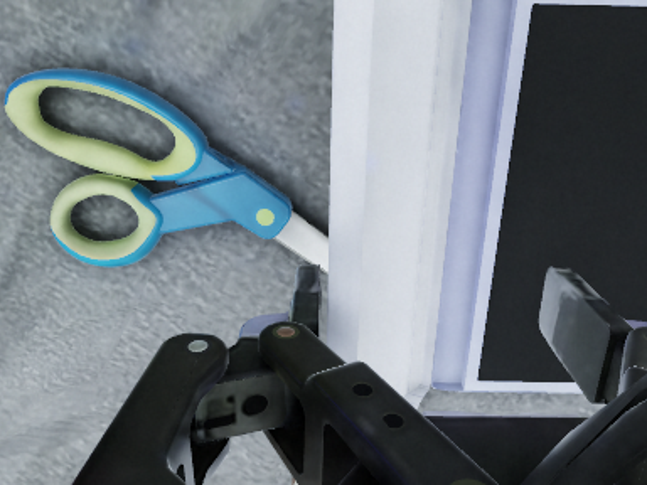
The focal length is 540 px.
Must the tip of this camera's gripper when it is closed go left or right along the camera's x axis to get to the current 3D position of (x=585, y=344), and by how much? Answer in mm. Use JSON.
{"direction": "right", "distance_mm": 34}

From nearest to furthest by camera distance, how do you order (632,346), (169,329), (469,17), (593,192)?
(632,346) → (469,17) → (593,192) → (169,329)

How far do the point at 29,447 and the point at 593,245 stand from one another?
31.6 centimetres

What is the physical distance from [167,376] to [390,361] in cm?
13.3

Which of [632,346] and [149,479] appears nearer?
[149,479]

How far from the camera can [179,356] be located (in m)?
0.110

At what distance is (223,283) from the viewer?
265mm

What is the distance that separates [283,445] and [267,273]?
0.150 meters

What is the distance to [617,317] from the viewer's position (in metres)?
0.132

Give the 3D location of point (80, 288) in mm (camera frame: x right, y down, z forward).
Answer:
(-120, 23, 268)

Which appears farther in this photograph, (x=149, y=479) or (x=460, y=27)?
(x=460, y=27)

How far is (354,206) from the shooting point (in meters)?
0.129

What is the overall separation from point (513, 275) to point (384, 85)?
138mm

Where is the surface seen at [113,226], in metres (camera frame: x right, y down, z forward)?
(-0.099, -0.008, 0.256)

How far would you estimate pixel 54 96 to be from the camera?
234 mm

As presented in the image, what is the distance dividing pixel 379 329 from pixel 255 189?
85 mm

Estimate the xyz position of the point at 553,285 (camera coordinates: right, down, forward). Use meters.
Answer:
(0.068, 0.013, 0.159)

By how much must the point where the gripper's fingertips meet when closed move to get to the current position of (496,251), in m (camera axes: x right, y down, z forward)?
(0.047, -0.009, 0.079)

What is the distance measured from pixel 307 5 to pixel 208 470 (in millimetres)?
180

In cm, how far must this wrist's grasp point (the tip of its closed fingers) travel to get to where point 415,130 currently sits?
6.1

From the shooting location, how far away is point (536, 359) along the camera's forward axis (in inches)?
10.68

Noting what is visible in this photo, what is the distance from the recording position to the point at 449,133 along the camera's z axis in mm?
234

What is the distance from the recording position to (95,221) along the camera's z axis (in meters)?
0.255

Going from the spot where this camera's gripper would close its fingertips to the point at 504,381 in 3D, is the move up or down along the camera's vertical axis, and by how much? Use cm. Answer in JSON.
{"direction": "down", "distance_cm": 5.8}

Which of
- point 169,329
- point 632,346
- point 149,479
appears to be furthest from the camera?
point 169,329

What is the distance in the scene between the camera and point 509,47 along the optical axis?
0.719 ft

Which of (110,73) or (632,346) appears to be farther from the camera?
(110,73)
